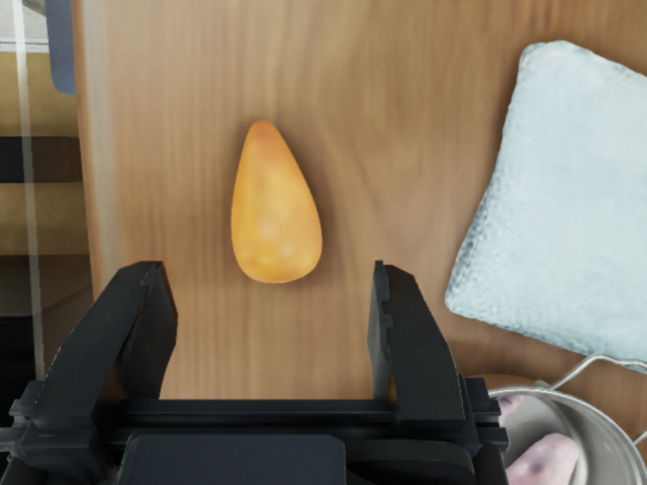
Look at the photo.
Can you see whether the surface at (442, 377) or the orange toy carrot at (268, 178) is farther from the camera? orange toy carrot at (268, 178)
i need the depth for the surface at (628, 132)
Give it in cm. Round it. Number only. 19
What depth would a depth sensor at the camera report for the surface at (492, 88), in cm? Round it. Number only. 20
